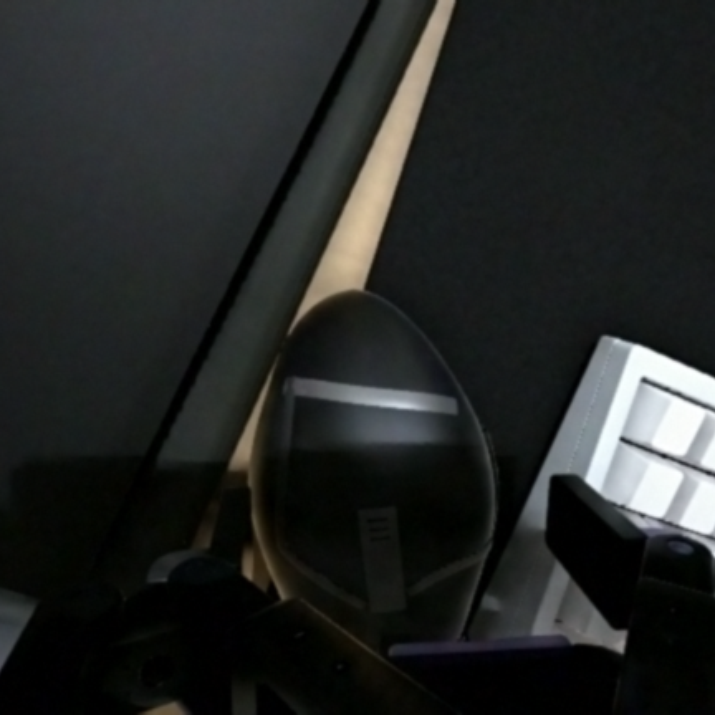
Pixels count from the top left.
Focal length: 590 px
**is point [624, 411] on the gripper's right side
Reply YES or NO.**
YES

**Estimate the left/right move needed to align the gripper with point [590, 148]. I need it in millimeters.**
right: 63

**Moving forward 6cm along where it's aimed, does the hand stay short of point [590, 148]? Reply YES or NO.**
NO

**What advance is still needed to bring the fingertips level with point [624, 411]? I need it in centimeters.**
0.6

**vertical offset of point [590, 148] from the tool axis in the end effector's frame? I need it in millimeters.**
up: 97

